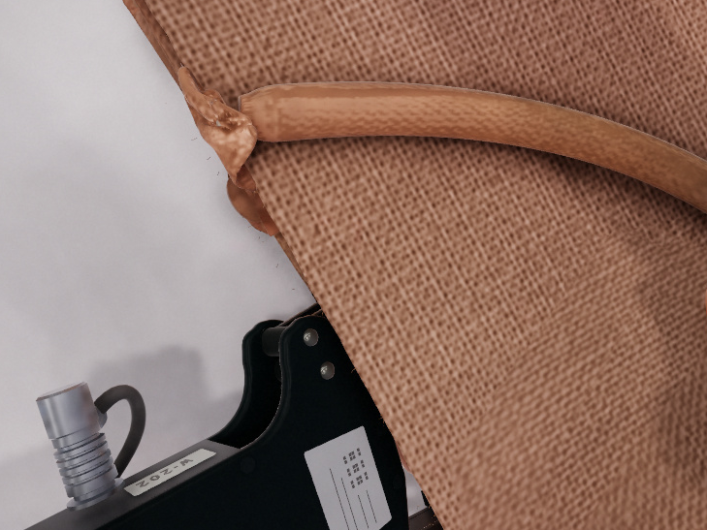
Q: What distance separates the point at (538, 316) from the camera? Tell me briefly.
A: The depth is 167 mm.
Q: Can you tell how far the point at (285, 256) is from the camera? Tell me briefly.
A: The camera is 229 mm from the point at (285, 256).
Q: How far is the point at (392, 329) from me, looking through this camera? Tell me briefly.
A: Estimated at 153 mm.
